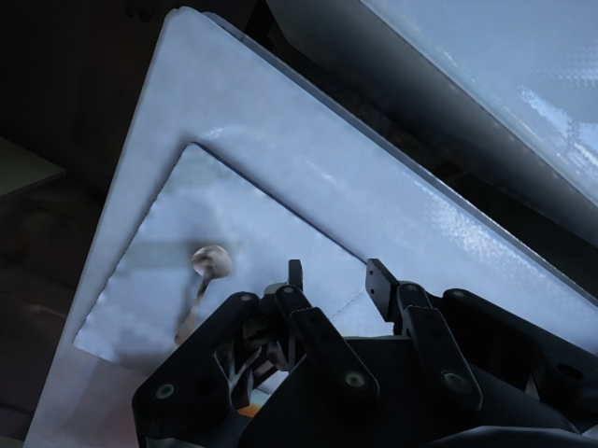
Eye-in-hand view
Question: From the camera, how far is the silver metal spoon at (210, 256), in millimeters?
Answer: Somewhere near 236 mm.

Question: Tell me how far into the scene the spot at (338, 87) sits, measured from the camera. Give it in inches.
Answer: Roughly 39.0 in from the viewpoint.

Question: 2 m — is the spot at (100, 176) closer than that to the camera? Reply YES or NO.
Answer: YES

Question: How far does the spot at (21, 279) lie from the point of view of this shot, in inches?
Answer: 31.3 in or so.

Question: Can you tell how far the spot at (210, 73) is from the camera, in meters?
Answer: The camera is 0.176 m from the spot at (210, 73).

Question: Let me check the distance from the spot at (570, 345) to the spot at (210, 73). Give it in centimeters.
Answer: Estimated: 22.0 cm.

